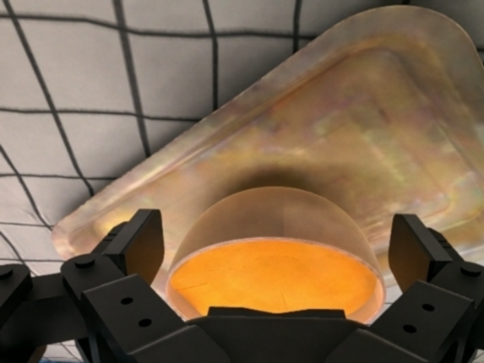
How far is the spot at (398, 135) from where the picture was taken? Round it. Say it as you would aloud.
eight inches
Which way must you shift to be aligned with the spot at (398, 135): left or right?
right
How far is the spot at (424, 220) from where the fingertips are? Round it. Say it as you would aloud.
five inches
For the spot at (374, 205), what's the left/right correction for the gripper? Round it. Say it as you would aloud.
right by two inches
